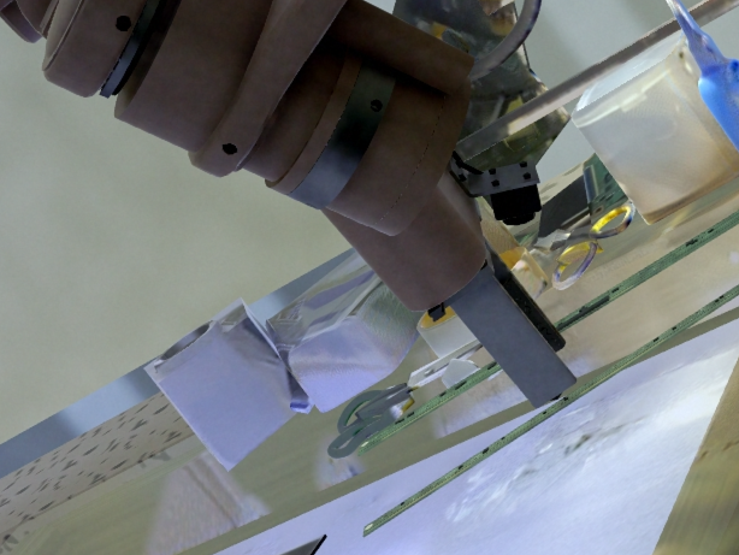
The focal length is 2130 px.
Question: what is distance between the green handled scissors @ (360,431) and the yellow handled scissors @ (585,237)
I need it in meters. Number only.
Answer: 0.18

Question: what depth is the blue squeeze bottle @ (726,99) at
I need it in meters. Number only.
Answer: 1.18

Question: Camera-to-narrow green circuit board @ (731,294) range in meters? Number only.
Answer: 1.08

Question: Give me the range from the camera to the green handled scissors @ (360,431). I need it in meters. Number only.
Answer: 1.27

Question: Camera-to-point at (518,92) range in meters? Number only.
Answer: 1.41

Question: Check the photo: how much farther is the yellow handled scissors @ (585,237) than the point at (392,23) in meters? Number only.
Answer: 0.58

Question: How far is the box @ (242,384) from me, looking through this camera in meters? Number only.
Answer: 1.43

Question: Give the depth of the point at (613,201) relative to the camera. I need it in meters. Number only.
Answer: 1.35

